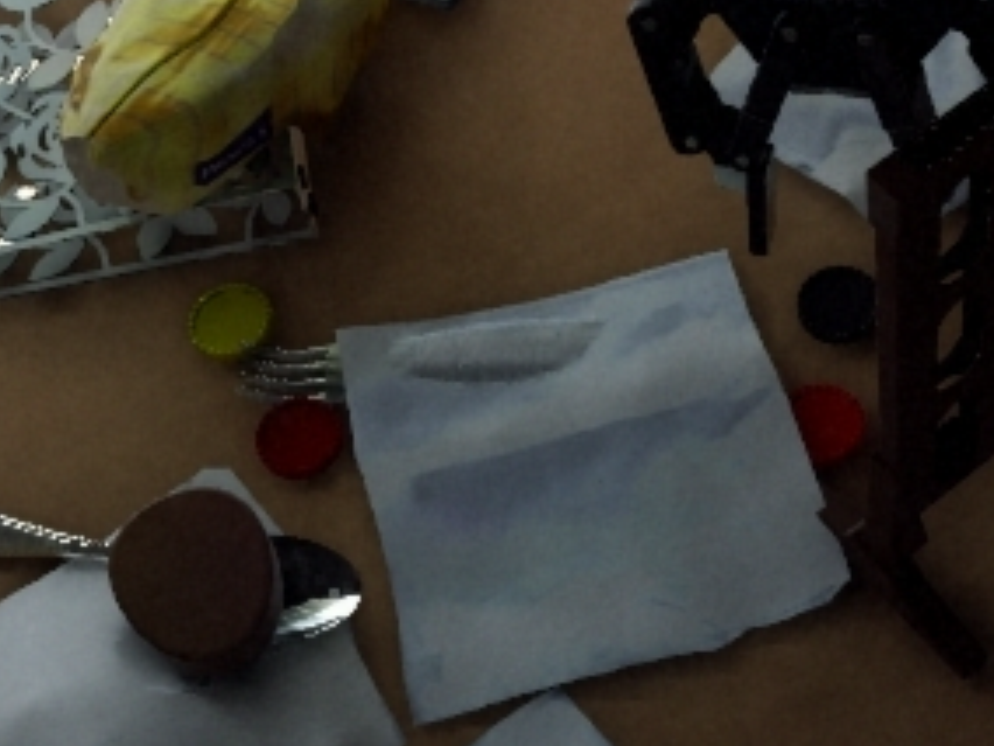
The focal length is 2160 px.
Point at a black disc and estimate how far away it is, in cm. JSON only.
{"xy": [845, 288], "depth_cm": 83.5}
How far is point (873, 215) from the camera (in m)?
0.581
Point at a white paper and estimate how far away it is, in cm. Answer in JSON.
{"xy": [624, 411], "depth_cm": 80.1}
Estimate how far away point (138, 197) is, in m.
0.808
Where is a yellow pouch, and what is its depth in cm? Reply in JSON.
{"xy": [250, 71], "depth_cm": 79.8}
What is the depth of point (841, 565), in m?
0.771
